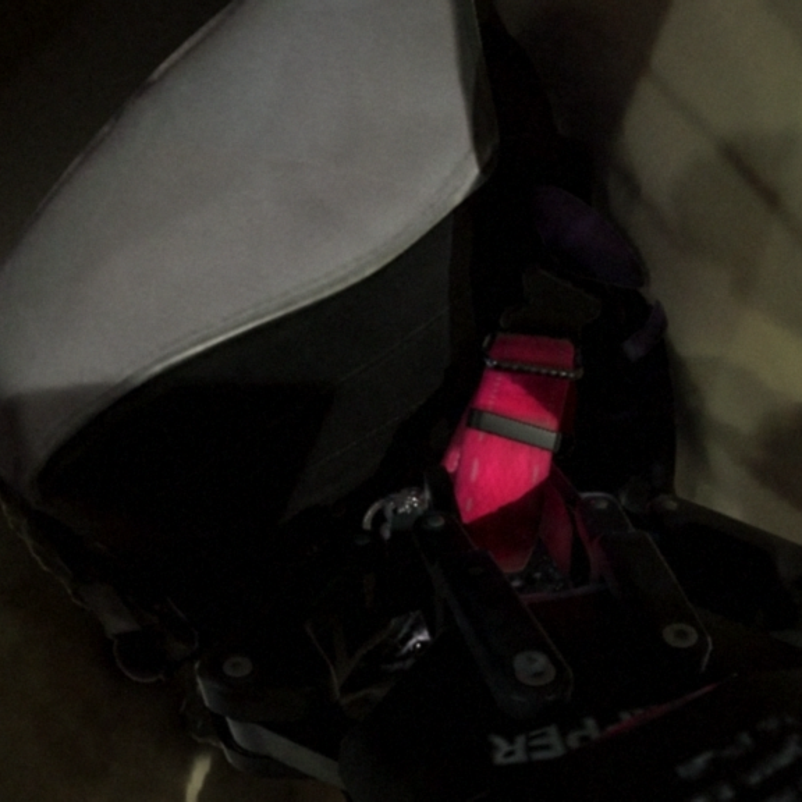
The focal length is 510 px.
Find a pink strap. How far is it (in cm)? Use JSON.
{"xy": [493, 440], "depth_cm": 14.6}
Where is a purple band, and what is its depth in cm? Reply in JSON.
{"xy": [568, 226], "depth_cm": 15.9}
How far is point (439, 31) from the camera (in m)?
0.086
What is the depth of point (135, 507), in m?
0.144
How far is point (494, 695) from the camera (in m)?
0.067
